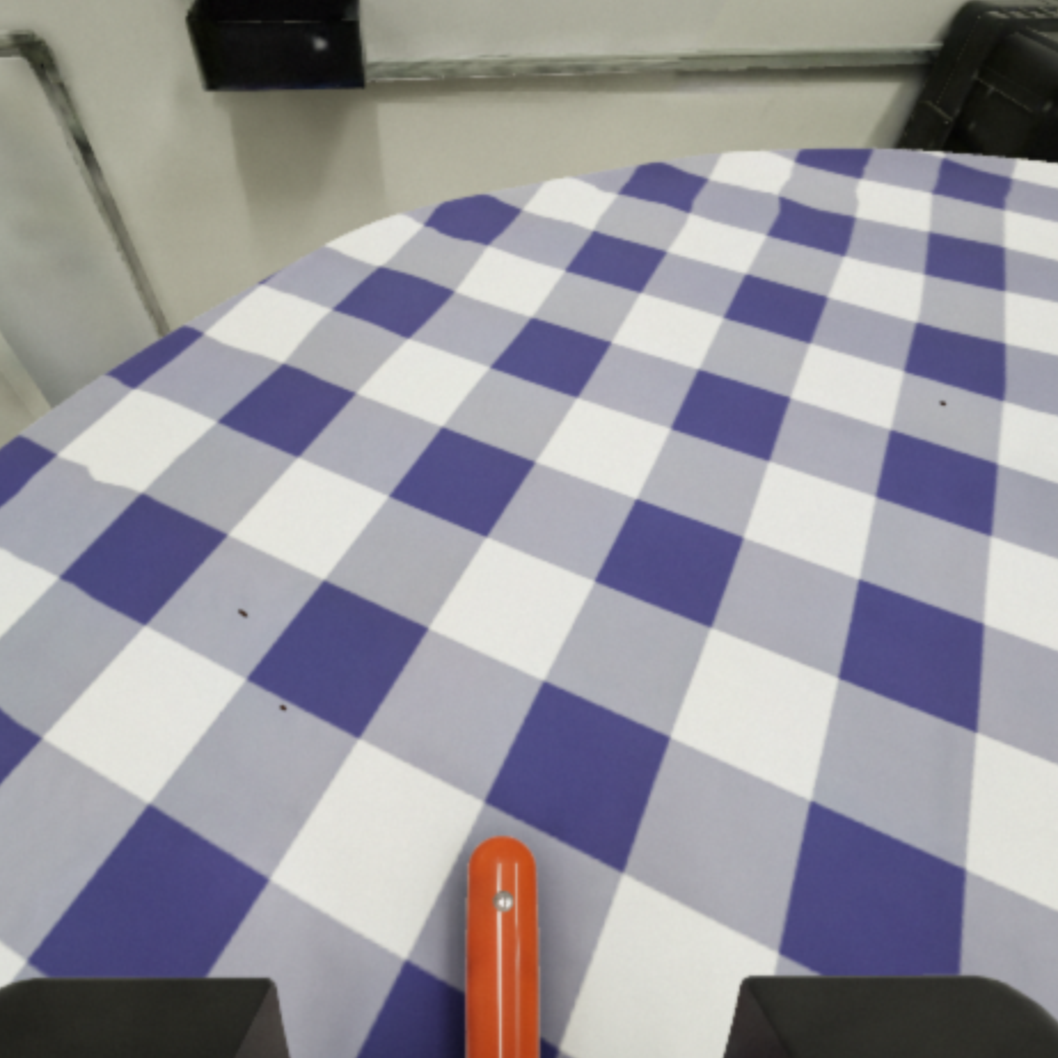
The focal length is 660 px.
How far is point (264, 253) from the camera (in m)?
1.142
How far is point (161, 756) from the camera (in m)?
0.191
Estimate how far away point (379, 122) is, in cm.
100.1
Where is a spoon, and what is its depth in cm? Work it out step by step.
Position in the image: (500, 976)
Edge pixels: (464, 979), (537, 978)
Apparent span = √((537 - 464)² + (979 - 978)²) = 73 px
Physical span ≈ 1.7 cm
Distance = focal length · physical span / apparent span = 660 · 1.7 / 73 = 15.4 cm
